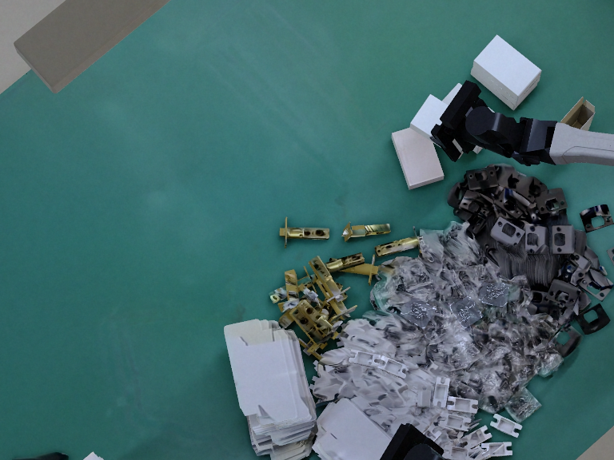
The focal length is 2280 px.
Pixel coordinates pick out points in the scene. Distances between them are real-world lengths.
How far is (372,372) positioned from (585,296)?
440mm

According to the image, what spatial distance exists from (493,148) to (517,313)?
362 mm

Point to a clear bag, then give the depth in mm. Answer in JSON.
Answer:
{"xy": [472, 315], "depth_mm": 4340}

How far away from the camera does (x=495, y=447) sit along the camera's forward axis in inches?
170.06

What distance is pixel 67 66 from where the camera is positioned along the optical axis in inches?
114.31

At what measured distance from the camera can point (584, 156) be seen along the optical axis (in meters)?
4.099

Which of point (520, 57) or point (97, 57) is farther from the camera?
point (520, 57)

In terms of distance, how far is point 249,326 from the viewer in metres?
4.272

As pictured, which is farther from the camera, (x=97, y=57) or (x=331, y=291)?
(x=331, y=291)

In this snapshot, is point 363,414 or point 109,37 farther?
point 363,414

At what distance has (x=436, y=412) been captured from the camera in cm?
429.2

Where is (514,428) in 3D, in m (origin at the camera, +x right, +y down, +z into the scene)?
(0.392, 0.376, 4.316)

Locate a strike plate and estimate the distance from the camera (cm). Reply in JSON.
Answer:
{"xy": [574, 339], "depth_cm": 436.7}

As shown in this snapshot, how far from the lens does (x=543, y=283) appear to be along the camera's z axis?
14.316 feet

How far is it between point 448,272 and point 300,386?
0.372 meters

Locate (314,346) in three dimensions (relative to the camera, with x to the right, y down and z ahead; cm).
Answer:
(1.4, 22.1, 433.8)

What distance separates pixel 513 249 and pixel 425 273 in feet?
0.594

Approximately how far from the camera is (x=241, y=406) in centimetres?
423.4

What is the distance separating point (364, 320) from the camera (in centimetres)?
435.8
